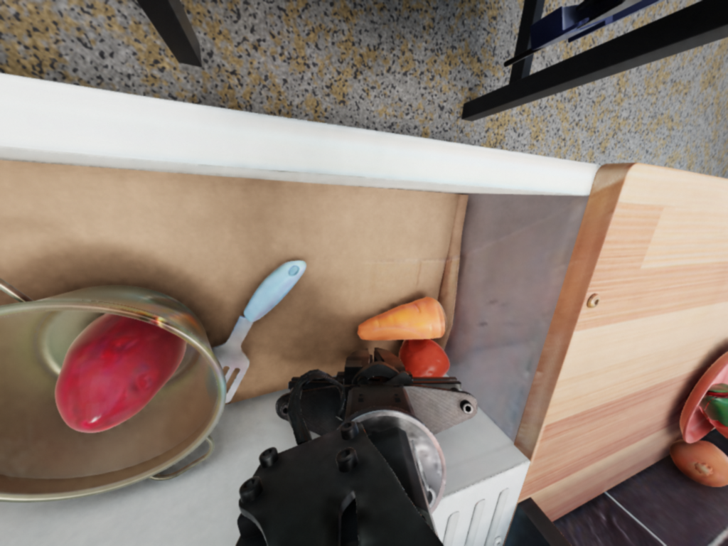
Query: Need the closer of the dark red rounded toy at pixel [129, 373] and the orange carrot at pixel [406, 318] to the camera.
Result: dark red rounded toy
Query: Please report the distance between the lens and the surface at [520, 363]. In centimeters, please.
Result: 15.2
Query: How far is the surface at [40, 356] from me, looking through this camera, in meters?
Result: 0.118
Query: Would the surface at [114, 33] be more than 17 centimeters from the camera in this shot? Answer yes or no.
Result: Yes.
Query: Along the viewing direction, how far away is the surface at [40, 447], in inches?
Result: 4.3
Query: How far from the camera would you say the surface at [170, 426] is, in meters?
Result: 0.130
